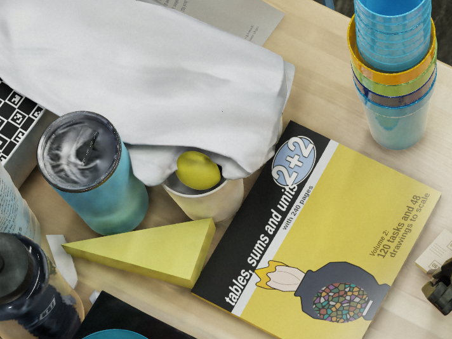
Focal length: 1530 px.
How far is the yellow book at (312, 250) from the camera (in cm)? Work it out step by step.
Actual size ≈ 22.8 cm
Edges: (267, 333), (364, 155)
Size in pixels = √((364 − 267)² + (333 − 155)²) = 203 px
Distance = focal length × actual size ÷ size in pixels = 1530 × 22.8 ÷ 203 = 171.8 cm
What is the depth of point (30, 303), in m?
1.512
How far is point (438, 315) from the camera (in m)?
1.660
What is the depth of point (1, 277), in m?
1.488
